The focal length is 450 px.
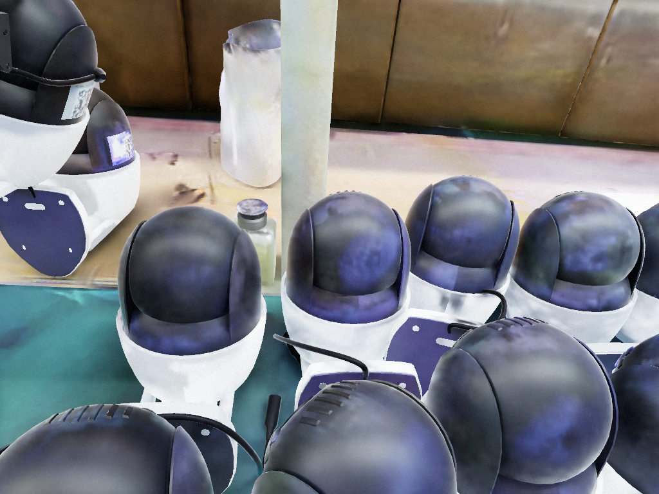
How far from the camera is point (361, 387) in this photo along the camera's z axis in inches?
8.24

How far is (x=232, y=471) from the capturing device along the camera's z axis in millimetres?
276

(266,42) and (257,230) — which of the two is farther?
(266,42)

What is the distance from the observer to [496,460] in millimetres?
223

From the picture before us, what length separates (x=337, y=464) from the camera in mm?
177

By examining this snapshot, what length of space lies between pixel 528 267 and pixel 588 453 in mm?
196

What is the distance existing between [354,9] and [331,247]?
0.63 meters

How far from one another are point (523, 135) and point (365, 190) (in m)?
0.46

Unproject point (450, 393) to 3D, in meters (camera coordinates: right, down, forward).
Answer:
(0.065, 0.079, 0.243)

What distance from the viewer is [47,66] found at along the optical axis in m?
0.30

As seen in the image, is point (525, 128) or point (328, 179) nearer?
point (328, 179)

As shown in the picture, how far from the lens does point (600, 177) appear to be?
0.78m

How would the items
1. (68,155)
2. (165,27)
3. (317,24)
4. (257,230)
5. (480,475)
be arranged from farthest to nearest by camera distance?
(165,27), (257,230), (68,155), (317,24), (480,475)

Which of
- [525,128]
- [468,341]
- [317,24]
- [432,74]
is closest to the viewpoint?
[468,341]

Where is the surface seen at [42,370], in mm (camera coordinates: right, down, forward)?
(-244, 105, 382)

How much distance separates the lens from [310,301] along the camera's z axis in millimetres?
339

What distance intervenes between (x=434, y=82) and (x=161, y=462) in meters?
0.85

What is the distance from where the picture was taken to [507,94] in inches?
35.02

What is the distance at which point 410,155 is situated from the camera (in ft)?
2.59

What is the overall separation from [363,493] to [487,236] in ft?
0.80

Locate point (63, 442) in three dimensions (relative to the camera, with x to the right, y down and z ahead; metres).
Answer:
(-0.101, 0.074, 0.171)

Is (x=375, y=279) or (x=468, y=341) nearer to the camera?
(x=468, y=341)

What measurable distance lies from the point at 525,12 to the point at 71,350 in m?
0.87
